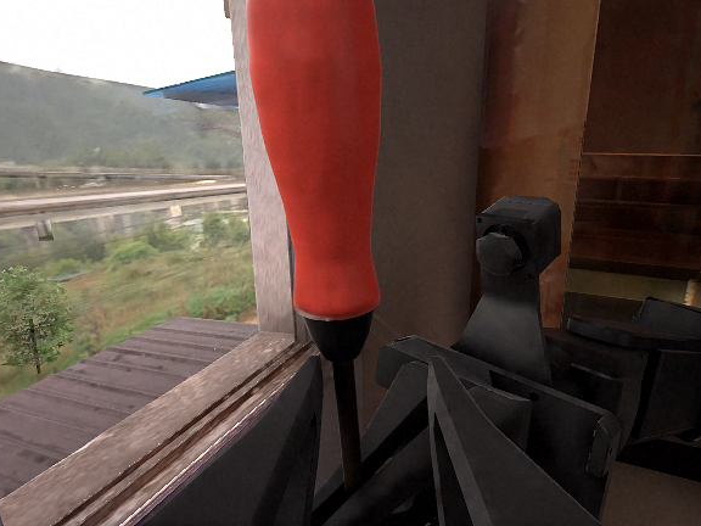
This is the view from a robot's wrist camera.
1. Tell me which of the surface at (482, 217) and the surface at (566, 78) is more distant from the lens.
A. the surface at (566, 78)
B. the surface at (482, 217)
A.
2. What depth does the camera see the surface at (364, 65) at?
A. 0.06 metres
B. 0.04 metres
C. 0.09 metres
D. 0.13 metres
C.
3. Can you tell if the surface at (428, 144) is closer to the camera than the surface at (387, 135)?
A. No
B. Yes
A.
4. How do the surface at (562, 272) and the surface at (521, 494) compare, which is closer to the camera?
A. the surface at (521, 494)
B. the surface at (562, 272)
A.
